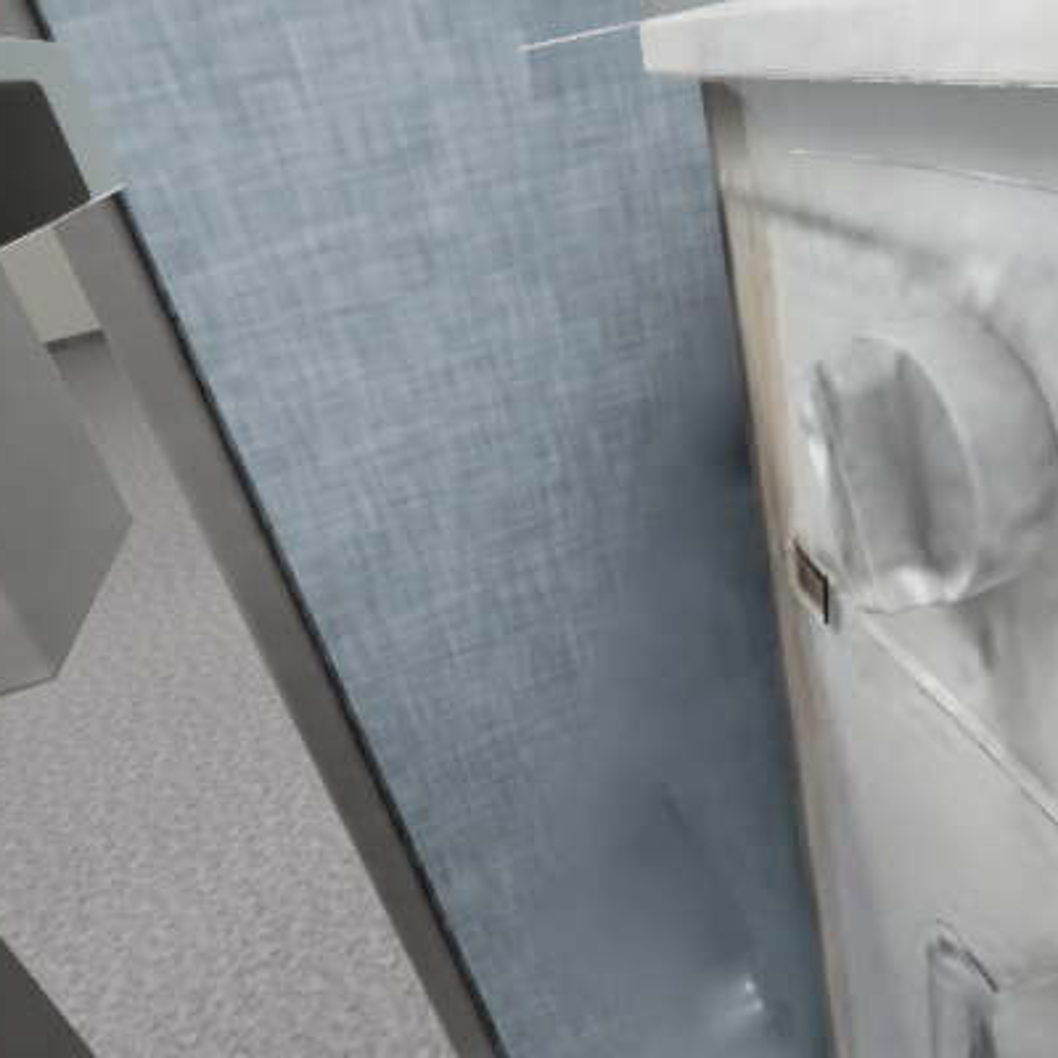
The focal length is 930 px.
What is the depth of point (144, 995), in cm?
78.4
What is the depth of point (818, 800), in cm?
26.7
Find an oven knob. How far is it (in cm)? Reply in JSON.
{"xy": [892, 440], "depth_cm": 13.2}
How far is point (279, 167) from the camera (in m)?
0.26
